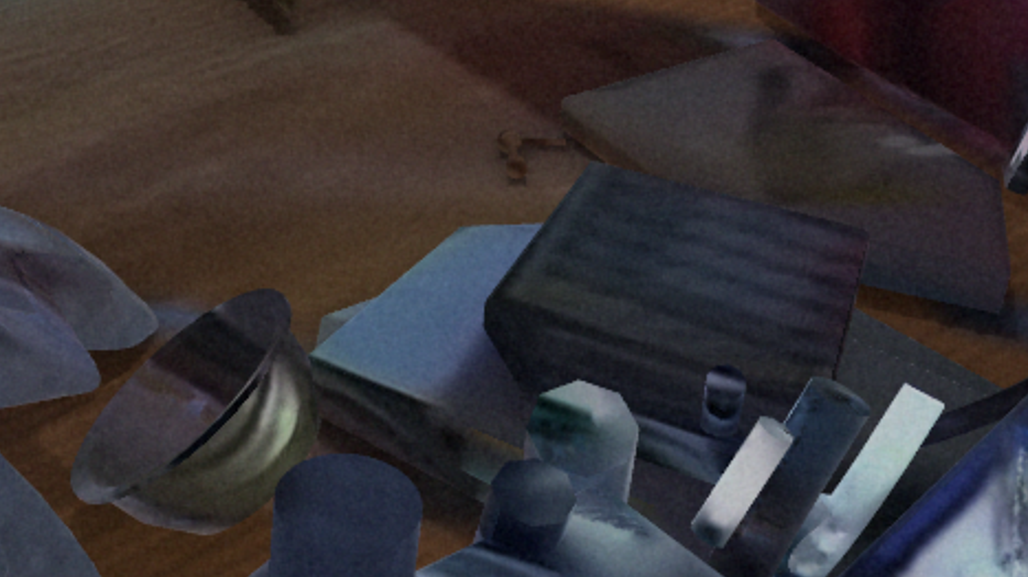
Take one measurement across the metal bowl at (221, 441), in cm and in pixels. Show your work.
Physical size ≈ 7.5 cm
Edges: (125, 512), (296, 341)
Size in pixels = √((296 − 125)² + (512 − 341)²) = 242 px
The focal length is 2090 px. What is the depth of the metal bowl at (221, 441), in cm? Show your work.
Distance from the camera = focal length × physical size ÷ size in pixels = 2090 × 7.5 ÷ 242 = 64.8 cm
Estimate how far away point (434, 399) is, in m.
0.70
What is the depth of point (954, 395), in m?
0.70
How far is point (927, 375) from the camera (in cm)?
71.6
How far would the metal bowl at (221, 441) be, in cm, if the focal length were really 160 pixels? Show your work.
Distance from the camera = focal length × physical size ÷ size in pixels = 160 × 7.5 ÷ 242 = 5.0 cm
